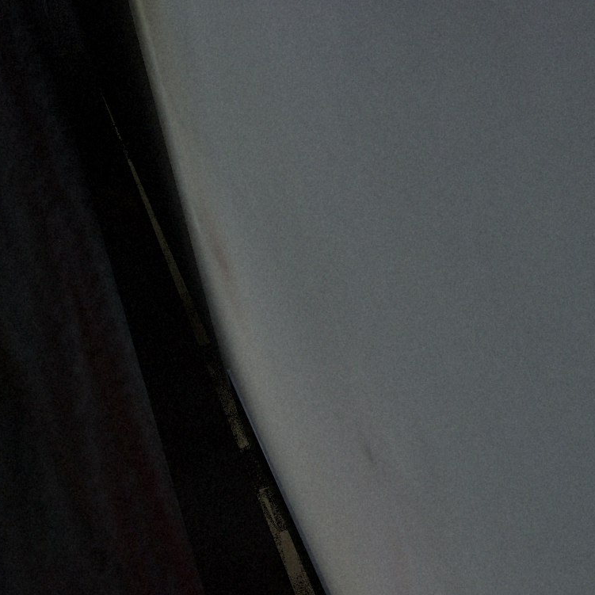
Q1. Which is further into the scene, the spot at column 176, row 552 or the spot at column 114, row 591?
A1. The spot at column 176, row 552.

Q2. the depth at the spot at column 457, row 70?
A2. About 133mm.

Q3. how much further back is the spot at column 74, row 416 compared to the spot at column 516, row 383
A3. About 65mm.

Q4. depth check: the spot at column 104, row 560 vs the spot at column 390, row 494, which is farther
A4. The spot at column 390, row 494.

Q5. What's the as-the-crow-flies distance from the spot at column 176, row 552 to the spot at column 457, row 70?
A5. About 410mm.

